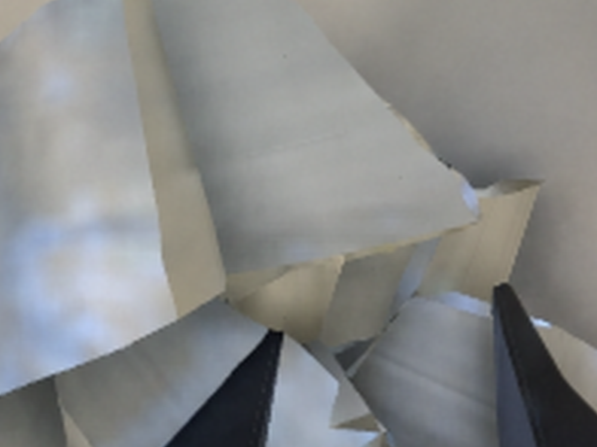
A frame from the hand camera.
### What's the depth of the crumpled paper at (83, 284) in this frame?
about 14.5 centimeters

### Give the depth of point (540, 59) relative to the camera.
about 22.8 centimeters

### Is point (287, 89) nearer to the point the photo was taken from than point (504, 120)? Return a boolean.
true

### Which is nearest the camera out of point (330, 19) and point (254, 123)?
point (254, 123)

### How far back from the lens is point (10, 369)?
about 14.7 centimeters

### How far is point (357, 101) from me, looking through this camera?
about 17.7 centimeters

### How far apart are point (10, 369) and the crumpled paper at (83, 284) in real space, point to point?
about 1.3 centimeters

